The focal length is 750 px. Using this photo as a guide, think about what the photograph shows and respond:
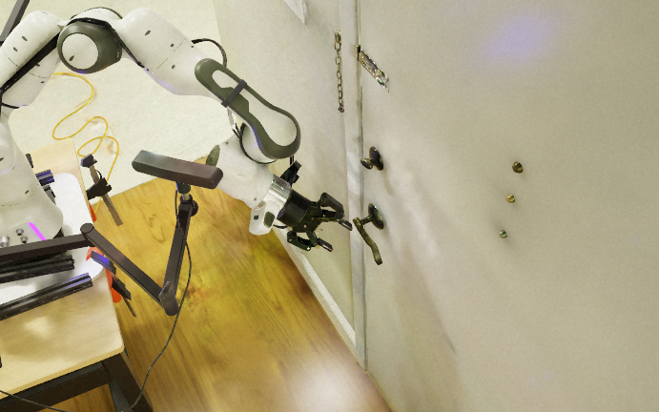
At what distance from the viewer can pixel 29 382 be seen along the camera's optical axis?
1656 mm

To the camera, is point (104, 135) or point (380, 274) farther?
point (104, 135)

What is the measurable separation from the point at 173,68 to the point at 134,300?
4.765 feet

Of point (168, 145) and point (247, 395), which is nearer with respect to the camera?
point (247, 395)

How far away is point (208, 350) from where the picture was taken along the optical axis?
2.59 metres

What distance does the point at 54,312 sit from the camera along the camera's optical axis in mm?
1768

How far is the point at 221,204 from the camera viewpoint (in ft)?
9.83

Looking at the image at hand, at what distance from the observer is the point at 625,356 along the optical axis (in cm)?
106.2

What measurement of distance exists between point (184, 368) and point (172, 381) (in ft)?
0.19

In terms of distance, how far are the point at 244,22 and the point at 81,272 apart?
2.646 feet

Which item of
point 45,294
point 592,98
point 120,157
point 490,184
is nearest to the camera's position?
point 592,98

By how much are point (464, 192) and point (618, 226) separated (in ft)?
1.23

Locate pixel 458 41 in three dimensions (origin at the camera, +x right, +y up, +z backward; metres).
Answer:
(0.189, 0.242, -1.107)

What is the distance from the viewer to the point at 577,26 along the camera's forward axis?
0.86m

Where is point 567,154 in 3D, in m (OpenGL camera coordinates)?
(0.309, 0.067, -0.981)

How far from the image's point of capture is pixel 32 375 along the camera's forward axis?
1.67 m

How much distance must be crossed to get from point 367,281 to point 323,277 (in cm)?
47.3

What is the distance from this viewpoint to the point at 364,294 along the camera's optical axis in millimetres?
2140

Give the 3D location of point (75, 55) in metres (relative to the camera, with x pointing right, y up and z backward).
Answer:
(-0.481, 0.285, -1.414)

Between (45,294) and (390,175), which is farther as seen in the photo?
(45,294)

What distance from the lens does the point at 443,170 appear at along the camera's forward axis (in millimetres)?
1335

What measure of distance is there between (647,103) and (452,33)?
36.9 centimetres

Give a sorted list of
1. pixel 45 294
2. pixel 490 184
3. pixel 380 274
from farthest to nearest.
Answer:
pixel 380 274 > pixel 45 294 > pixel 490 184
